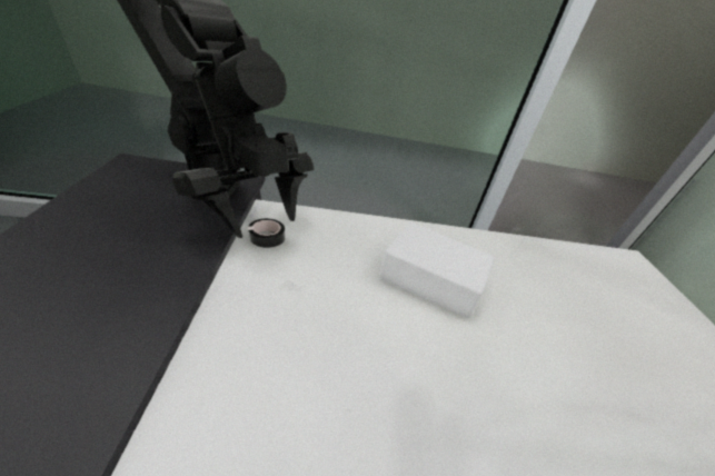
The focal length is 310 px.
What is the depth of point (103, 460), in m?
0.249
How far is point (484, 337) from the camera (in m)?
0.440
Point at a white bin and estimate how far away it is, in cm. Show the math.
Position in the image: (454, 286)
Edge pixels: (389, 246), (484, 289)
Apparent size = sqrt((484 - 389)**2 + (289 - 246)**2) = 104 px
Real size ~ 15.0 cm
Depth = focal length * real size / apparent size = 310 * 15.0 / 104 = 44.7 cm
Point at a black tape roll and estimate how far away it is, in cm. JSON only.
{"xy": [264, 243], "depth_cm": 47.8}
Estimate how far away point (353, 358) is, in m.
0.373
